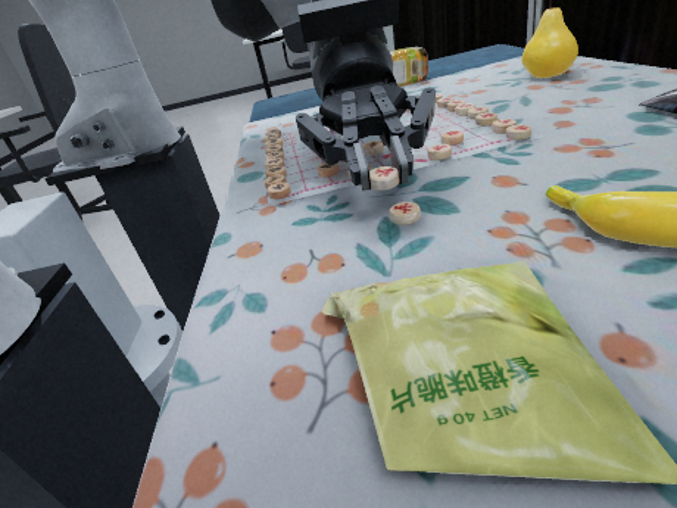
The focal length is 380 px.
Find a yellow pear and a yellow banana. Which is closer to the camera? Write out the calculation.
Yellow pear: pixel (552, 33), depth ≈ 55.6 cm
Yellow banana: pixel (670, 221), depth ≈ 22.1 cm
Compare the depths: 22.1 < 55.6
Closer: yellow banana
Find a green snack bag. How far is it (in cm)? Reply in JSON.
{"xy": [468, 337], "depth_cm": 17.5}
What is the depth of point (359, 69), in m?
0.36
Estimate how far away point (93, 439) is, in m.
0.33
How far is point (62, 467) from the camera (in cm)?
29.3
